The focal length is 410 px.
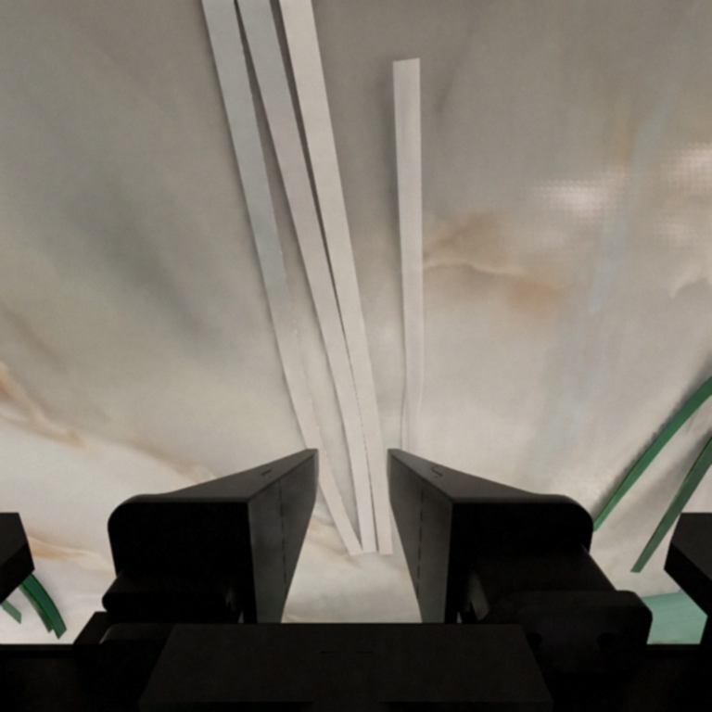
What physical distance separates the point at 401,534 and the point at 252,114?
0.15 meters

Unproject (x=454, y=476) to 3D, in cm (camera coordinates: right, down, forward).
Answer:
(2.5, 3.0, 10.4)

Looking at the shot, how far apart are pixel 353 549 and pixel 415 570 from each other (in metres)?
0.20

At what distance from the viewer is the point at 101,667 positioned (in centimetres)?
6.8

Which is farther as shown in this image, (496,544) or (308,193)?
(308,193)

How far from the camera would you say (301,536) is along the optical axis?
0.13 metres

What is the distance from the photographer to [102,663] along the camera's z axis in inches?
2.68

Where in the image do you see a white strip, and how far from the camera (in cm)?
(323, 151), 15.1 cm

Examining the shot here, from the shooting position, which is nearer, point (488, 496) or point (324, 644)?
point (324, 644)

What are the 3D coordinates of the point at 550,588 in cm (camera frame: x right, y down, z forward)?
(3.4, 4.1, 7.2)

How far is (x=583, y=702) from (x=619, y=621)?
0.054 feet

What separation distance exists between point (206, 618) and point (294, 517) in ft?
0.13

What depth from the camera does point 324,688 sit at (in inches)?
1.92

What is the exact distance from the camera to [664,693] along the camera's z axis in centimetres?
7.0

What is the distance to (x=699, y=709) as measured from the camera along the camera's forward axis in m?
0.06

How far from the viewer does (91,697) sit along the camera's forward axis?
0.07 meters

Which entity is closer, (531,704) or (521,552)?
(531,704)

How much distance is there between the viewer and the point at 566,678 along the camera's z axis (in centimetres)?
7.3
